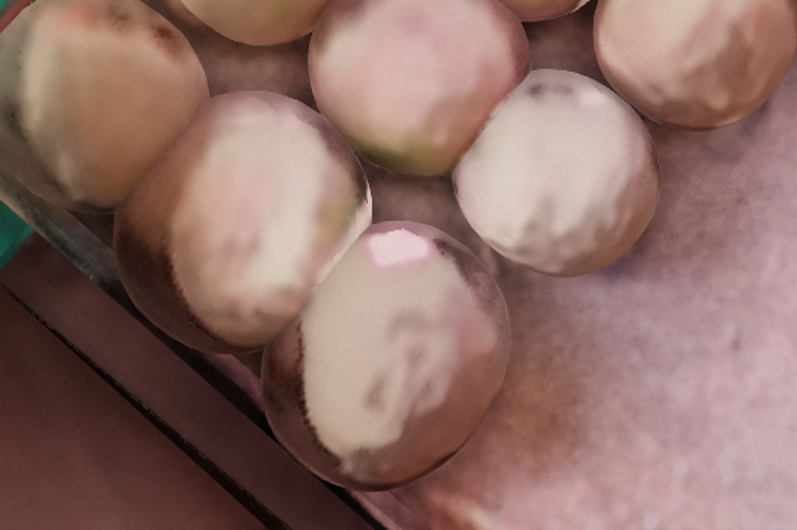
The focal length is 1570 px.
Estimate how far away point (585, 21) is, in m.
0.573
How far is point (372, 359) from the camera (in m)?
0.517
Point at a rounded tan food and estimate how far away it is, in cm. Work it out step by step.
Location: (66, 79)
Edge pixels: (13, 175), (153, 9)
Size in the image = sqrt((153 - 13)**2 + (175 - 9)**2) = 217 px
Actual size ~ 7.5 cm
Distance = focal length * actual size / size in the image = 1570 * 7.5 / 217 = 54.3 cm
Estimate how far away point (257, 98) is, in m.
0.544
